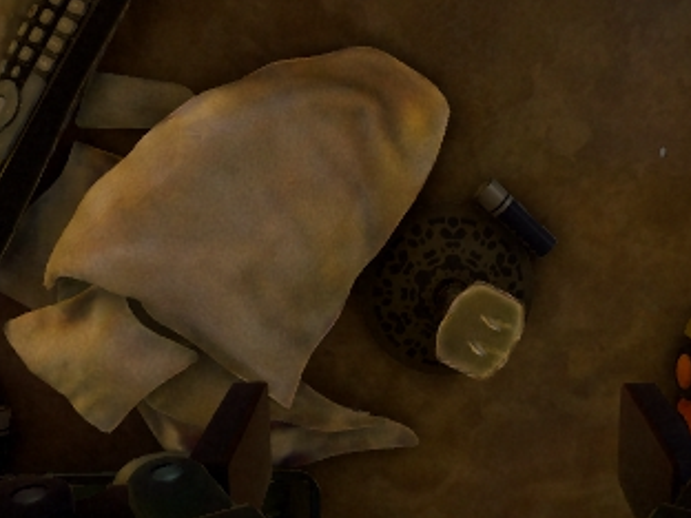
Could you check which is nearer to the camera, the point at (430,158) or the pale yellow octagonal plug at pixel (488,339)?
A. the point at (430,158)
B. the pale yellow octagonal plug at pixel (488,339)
B
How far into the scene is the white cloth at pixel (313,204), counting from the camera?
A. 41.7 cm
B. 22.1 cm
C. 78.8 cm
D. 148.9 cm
A
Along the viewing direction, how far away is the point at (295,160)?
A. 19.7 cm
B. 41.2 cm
B
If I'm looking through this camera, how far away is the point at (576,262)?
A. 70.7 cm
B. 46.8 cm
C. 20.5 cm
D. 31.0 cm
B
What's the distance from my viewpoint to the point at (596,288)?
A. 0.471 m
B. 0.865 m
A
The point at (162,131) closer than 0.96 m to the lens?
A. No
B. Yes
B
